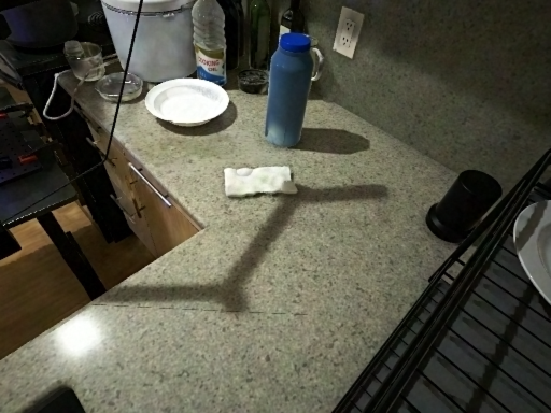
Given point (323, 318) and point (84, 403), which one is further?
point (323, 318)

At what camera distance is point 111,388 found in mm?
481

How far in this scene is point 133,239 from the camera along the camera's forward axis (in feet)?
5.618

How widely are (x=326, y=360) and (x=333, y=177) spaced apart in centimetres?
43.9

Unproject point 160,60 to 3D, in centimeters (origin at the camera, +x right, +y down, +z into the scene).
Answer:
(-33.9, -43.2, 96.6)

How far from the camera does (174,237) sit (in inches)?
42.70

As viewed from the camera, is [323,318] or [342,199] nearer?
[323,318]

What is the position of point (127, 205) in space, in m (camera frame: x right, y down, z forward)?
(-0.634, -0.002, 1.398)

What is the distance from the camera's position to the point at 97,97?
0.954 meters

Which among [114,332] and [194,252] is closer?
[114,332]

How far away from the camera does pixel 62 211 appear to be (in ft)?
5.859

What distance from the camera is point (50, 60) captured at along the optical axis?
38.84 inches

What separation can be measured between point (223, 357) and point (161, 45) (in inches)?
33.49

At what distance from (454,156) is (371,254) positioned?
0.401 metres

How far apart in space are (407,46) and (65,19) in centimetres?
100.7

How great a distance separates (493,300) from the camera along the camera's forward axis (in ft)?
1.079

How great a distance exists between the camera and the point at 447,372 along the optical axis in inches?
10.99
